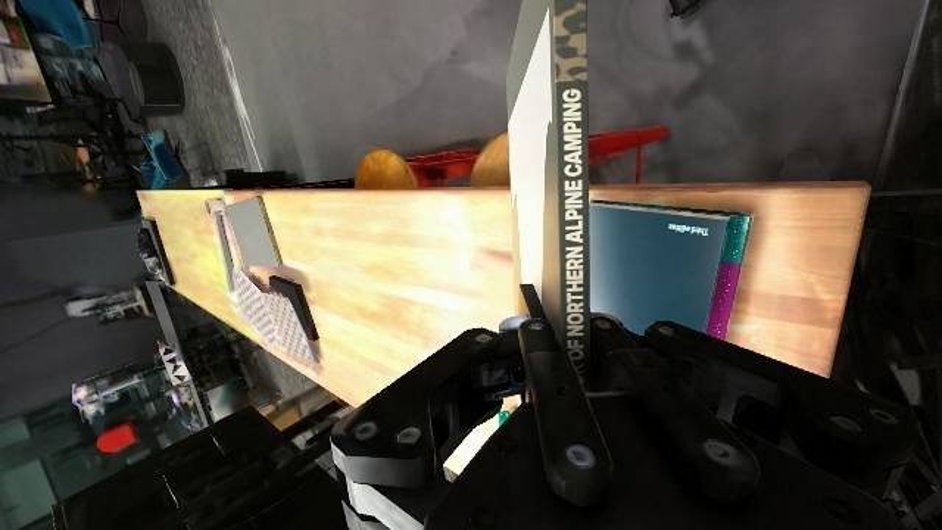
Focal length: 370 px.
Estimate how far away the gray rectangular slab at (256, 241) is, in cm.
109.9
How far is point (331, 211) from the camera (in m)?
0.834
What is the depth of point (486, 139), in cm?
165.6
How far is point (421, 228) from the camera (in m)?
0.654
